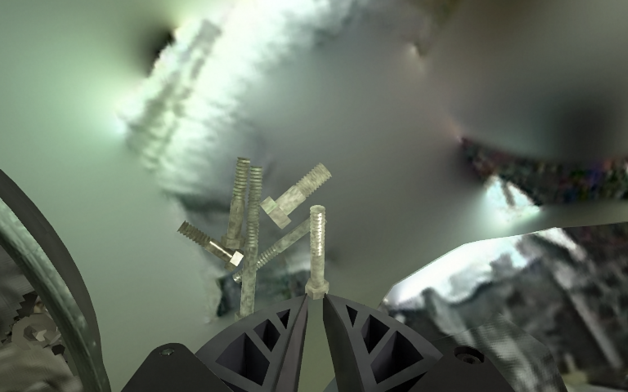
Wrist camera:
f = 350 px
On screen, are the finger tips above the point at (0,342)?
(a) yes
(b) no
a
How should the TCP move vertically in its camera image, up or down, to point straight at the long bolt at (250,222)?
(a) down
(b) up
b
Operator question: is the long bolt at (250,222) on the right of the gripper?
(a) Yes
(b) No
b
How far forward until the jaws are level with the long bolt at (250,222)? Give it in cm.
1.3 cm.
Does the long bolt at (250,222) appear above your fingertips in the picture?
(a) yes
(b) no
a
